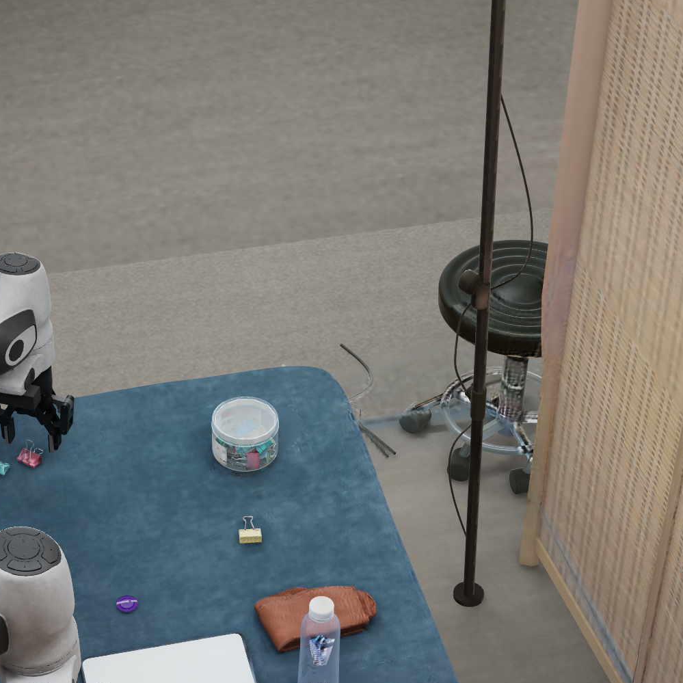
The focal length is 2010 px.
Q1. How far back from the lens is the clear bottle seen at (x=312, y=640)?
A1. 2.60 meters

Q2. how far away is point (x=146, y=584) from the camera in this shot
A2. 2.86 meters

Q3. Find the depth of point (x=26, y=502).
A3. 2.98 meters

